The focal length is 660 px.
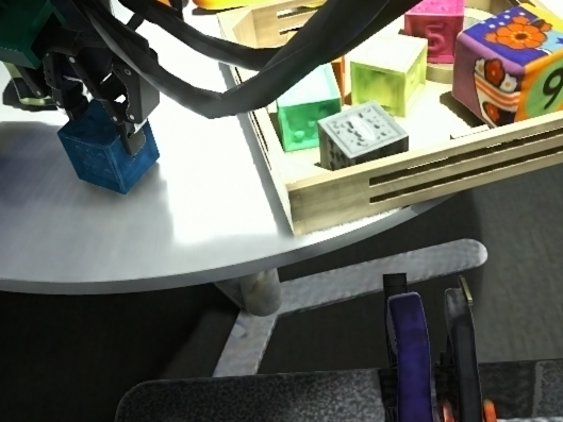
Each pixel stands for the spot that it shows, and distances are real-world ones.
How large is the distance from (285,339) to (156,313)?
0.930ft

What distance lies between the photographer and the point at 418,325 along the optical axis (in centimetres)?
35.6

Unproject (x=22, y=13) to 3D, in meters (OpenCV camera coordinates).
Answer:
(-0.144, -0.111, 0.371)

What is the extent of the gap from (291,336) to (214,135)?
2.503 feet

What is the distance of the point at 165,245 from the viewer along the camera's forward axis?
532 millimetres

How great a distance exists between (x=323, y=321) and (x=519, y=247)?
45.8 cm

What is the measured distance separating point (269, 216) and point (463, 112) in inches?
8.19

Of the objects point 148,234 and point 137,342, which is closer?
point 148,234

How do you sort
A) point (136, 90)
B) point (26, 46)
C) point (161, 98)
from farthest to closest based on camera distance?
point (161, 98), point (136, 90), point (26, 46)

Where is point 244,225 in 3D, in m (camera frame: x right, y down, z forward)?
(-0.030, 0.012, 0.537)

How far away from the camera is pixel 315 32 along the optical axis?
77 millimetres

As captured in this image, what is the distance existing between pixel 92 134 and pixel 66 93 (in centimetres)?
3.8

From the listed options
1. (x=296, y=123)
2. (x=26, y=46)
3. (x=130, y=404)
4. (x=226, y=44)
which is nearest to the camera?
(x=226, y=44)

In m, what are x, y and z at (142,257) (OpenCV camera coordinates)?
(-0.111, 0.037, 0.526)

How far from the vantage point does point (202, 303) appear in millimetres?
1389

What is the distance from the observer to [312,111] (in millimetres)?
561

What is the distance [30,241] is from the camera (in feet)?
1.81

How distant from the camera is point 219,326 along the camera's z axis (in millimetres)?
1344

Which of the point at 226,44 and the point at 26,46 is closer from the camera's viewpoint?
the point at 226,44

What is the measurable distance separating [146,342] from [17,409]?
26.5 cm

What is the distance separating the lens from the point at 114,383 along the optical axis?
128.1 cm

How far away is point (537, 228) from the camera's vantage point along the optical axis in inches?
56.31
